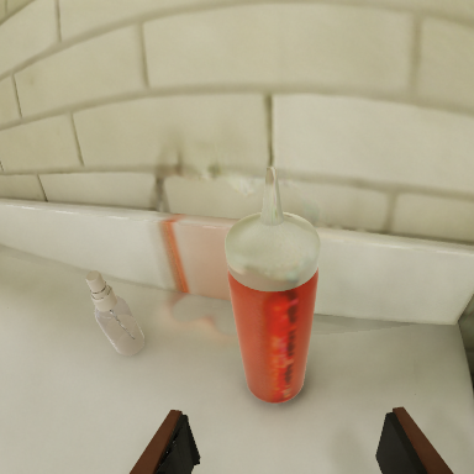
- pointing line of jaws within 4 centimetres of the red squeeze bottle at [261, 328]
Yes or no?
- yes
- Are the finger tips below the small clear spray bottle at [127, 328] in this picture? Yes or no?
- yes
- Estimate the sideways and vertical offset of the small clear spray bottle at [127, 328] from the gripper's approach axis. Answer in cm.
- 14.1 centimetres left, then 2.2 centimetres down
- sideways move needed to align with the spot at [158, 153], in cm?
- 11.4 centimetres left
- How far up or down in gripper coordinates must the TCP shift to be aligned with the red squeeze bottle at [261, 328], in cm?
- 1.9 centimetres up
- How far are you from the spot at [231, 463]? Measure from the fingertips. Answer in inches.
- 5.4 inches
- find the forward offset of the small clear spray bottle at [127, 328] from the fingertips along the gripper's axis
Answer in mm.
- 144 millimetres
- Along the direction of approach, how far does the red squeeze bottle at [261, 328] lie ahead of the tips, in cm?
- 6.8 centimetres
